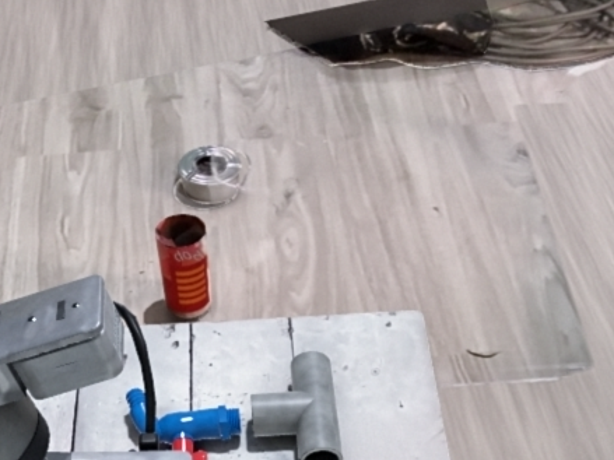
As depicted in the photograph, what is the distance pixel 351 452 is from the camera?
0.845m

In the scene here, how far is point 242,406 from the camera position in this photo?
0.881 m

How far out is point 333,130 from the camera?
1615 millimetres

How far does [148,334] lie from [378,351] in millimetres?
190

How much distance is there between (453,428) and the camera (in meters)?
1.197

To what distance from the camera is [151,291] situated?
53.70 inches

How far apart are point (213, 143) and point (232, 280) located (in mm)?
285

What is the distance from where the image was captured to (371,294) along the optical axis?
1.357m

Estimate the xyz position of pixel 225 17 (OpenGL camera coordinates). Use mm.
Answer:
(-130, 339, -1859)

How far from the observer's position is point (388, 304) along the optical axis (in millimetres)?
1344

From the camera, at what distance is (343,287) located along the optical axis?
1367 millimetres

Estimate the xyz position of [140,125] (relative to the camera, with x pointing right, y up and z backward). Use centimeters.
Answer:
(-23.6, 14.8, -163.1)
